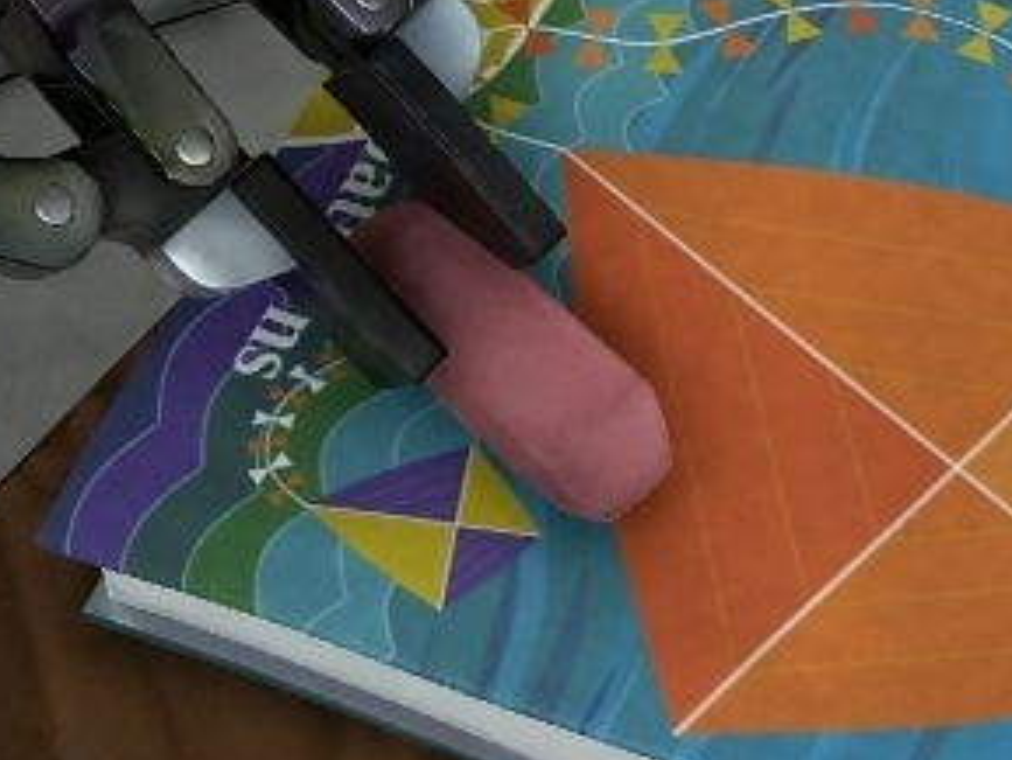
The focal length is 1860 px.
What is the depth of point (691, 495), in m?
0.272
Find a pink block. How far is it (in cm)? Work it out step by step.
Position in the image: (576, 397)
Opposite edges: (369, 217), (645, 493)
Size in pixels = sqrt((645 - 369)^2 + (493 - 217)^2) = 390 px
Real size ≈ 5.9 cm
Distance = focal length * real size / size in pixels = 1860 * 5.9 / 390 = 28.1 cm
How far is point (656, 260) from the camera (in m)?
0.295
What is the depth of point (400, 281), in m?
0.271
